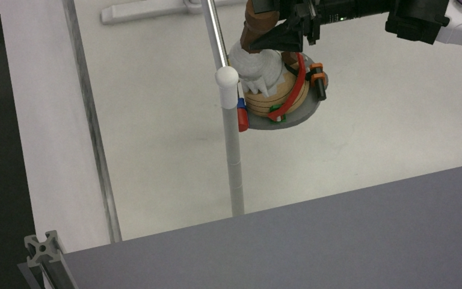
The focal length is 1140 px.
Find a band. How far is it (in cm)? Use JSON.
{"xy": [301, 74], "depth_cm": 176.0}
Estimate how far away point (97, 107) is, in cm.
213.4
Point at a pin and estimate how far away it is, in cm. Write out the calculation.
Pixel: (319, 82)
Edge pixels: (318, 78), (322, 100)
Size in the image = √((322 - 318)² + (100 - 78)²) = 22 px
Real size ≈ 3.6 cm
Depth = focal length × real size / size in the image = 1140 × 3.6 / 22 = 186.5 cm
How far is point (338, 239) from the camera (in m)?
1.119
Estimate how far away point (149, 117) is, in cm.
211.8
